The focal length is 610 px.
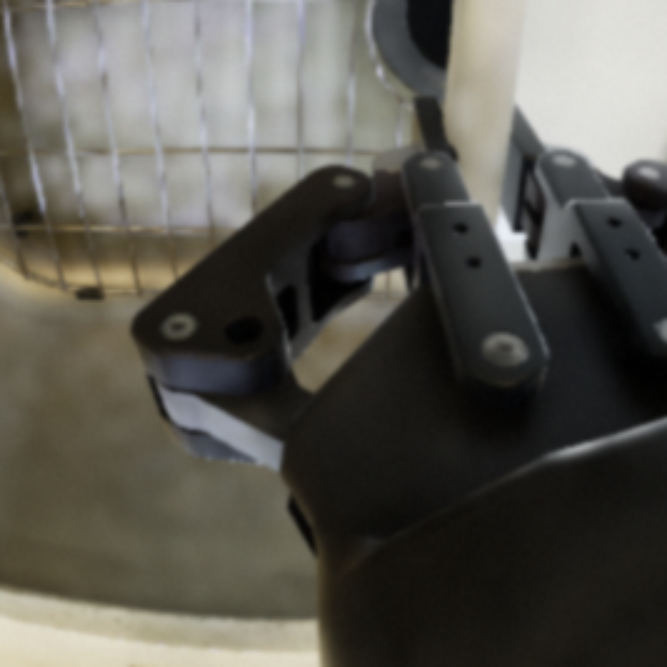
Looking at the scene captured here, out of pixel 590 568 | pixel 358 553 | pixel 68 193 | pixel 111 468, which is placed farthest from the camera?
pixel 68 193

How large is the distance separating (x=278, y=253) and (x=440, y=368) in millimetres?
34

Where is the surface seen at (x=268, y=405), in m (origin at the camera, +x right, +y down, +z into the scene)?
(-0.009, 0.011, 0.087)

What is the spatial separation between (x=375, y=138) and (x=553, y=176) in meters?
0.250

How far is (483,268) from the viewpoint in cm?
8.7

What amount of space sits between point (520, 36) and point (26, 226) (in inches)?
13.32

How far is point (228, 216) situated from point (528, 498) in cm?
35.1

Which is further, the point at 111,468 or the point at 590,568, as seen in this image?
the point at 111,468

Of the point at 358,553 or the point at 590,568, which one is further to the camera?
the point at 358,553

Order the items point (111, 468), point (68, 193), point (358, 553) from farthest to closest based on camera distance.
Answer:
1. point (68, 193)
2. point (111, 468)
3. point (358, 553)

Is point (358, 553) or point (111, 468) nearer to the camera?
point (358, 553)

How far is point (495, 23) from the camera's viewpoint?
10.6 centimetres

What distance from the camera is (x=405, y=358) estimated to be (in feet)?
0.280

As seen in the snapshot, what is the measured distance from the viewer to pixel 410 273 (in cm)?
12.9

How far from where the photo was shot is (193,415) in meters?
0.093

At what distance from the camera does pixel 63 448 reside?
1.094 ft

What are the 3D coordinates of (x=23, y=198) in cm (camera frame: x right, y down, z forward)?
(-20.6, -7.8, 35.7)

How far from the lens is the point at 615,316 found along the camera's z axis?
0.273 ft

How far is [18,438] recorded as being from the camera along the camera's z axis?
335 millimetres

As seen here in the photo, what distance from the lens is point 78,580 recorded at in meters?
0.284

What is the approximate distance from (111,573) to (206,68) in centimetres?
28.0

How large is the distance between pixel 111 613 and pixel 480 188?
24.3 centimetres

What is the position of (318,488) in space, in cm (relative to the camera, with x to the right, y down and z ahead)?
(-0.2, 1.9, 7.2)
